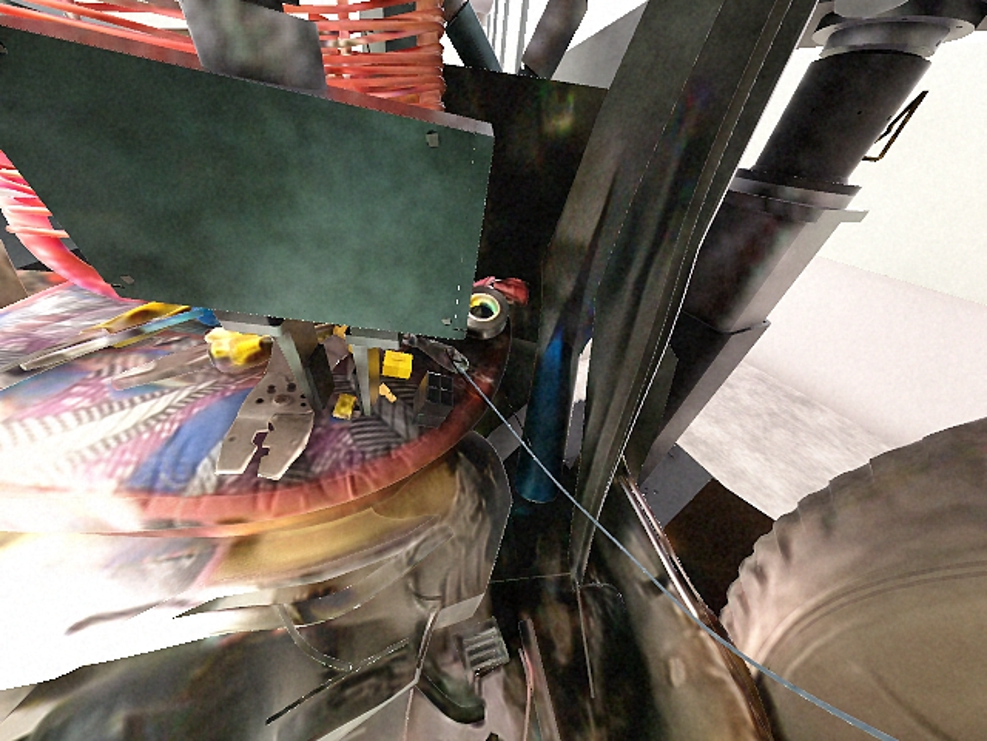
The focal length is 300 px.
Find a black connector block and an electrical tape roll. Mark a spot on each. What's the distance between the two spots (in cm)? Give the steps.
Black connector block: pixel (424, 414), depth ≈ 21.9 cm
Electrical tape roll: pixel (488, 295), depth ≈ 33.8 cm
Difference in the image plane ≈ 12.6 cm
Depth difference = 33.8 - 21.9 = 11.9 cm
Total distance = sqrt(difference in the image plane^2 + depth difference^2) = sqrt(12.6^2 + 11.9^2) = 17.3 cm
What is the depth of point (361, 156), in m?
0.096
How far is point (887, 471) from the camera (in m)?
0.202
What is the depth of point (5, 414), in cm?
17.6
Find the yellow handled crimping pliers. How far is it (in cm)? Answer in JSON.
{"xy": [287, 394], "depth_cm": 19.9}
